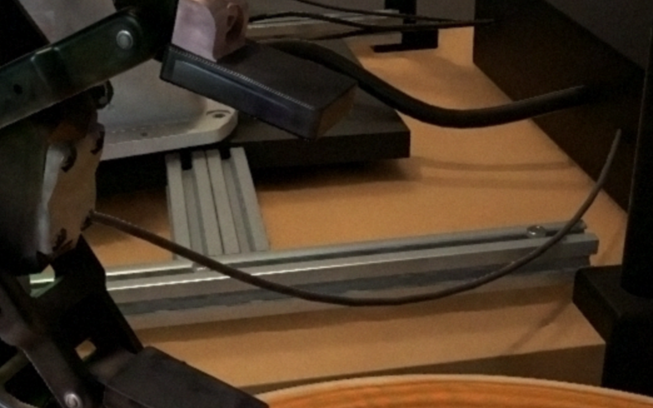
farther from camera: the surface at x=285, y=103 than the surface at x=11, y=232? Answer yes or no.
No.
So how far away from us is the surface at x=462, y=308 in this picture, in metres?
Roughly 0.611 m.
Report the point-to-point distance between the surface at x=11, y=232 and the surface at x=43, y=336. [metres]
Roughly 0.027 m.
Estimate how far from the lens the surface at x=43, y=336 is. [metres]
Roughly 0.280 m.
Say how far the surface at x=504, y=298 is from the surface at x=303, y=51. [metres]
Roughly 0.250 m.
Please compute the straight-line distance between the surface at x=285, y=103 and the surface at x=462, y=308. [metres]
Roughly 0.396 m.
